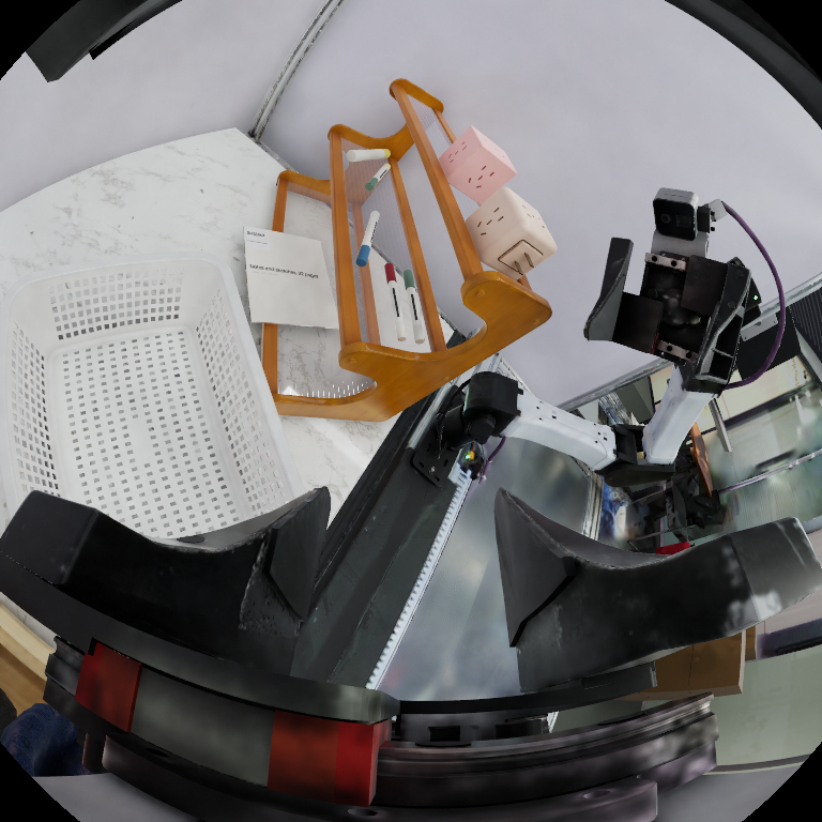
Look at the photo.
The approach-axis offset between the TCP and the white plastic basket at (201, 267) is 269 millimetres.
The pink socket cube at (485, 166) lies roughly 355 millimetres from the fingertips.
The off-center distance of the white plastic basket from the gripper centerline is 243 millimetres to the left.
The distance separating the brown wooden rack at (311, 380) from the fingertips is 360 millimetres.
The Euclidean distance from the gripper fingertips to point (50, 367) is 438 millimetres.
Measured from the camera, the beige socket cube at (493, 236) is 285 millimetres away.
